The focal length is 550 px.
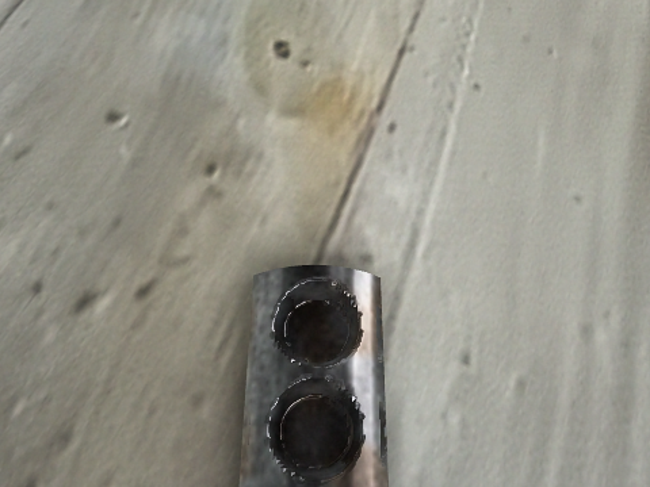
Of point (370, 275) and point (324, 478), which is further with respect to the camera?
point (370, 275)

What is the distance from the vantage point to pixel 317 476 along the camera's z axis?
0.368 feet

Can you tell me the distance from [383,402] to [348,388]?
10 millimetres

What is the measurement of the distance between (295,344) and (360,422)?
0.078ft

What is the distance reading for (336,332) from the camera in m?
0.131

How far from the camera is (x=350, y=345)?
127mm

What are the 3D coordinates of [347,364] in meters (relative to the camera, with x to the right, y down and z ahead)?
(0.005, 0.027, 0.122)

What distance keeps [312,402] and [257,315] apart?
0.024 m

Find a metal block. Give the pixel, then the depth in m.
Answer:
(327, 428), 0.122 m

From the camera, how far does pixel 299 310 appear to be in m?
0.133

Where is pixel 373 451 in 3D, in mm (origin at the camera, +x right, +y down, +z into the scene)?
(10, 45, 117)

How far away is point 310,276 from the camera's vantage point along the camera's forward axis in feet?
0.424

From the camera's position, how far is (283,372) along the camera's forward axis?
12.1 cm

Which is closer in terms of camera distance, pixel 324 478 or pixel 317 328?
pixel 324 478

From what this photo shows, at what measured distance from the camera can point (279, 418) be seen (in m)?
0.121

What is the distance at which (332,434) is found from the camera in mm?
121

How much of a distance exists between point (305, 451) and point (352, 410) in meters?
0.014
